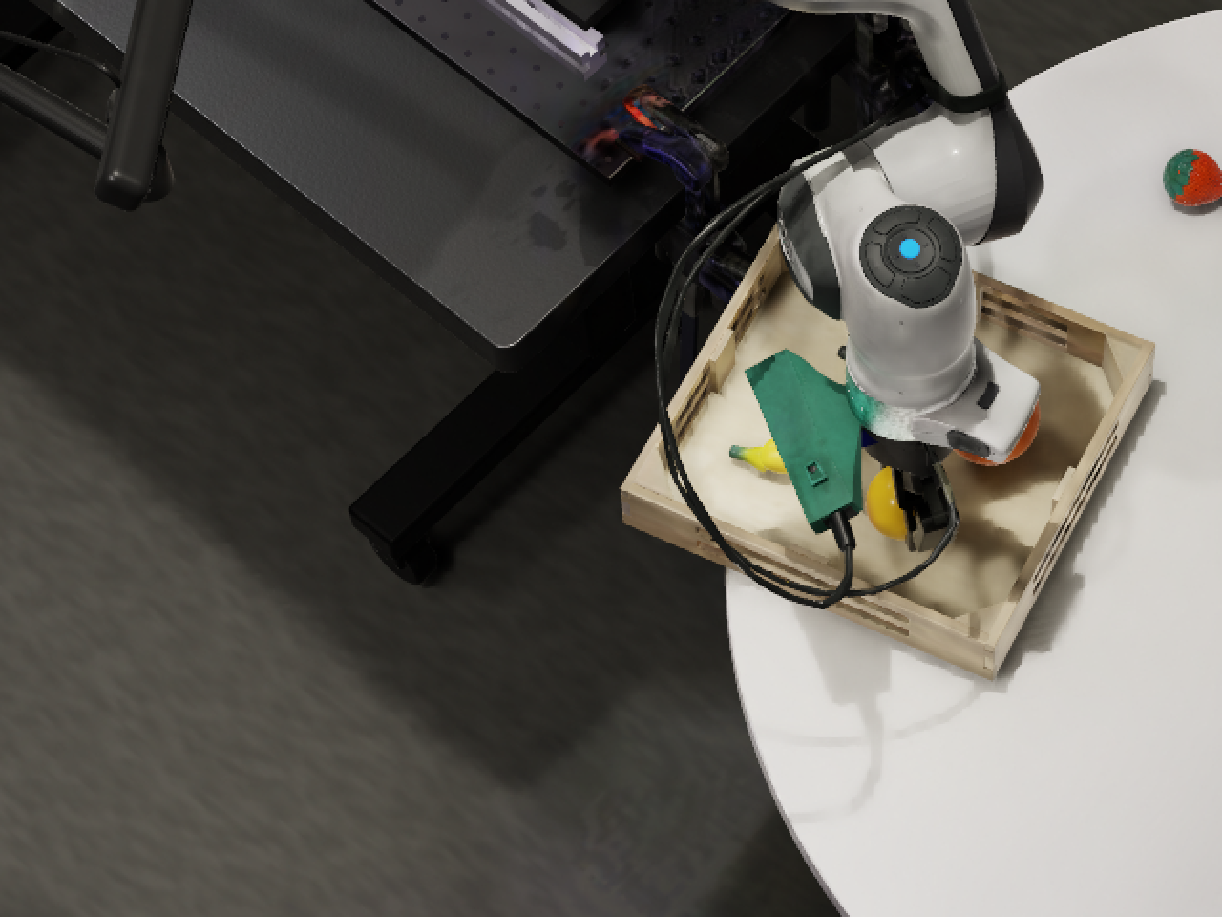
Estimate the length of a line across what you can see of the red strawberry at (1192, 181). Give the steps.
Actual size ≈ 4.3 cm
Edges: (1192, 149), (1192, 205)
Size in pixels = 205 - 149 = 56 px
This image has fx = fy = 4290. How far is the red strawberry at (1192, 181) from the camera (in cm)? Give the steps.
Depth = focal length * actual size / size in pixels = 4290 * 4.3 / 56 = 329.4 cm
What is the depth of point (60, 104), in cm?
283.4
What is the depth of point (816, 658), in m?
3.102
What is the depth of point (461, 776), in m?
3.897
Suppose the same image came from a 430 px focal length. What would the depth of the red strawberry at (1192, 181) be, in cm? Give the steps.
Depth = focal length * actual size / size in pixels = 430 * 4.3 / 56 = 33.0 cm
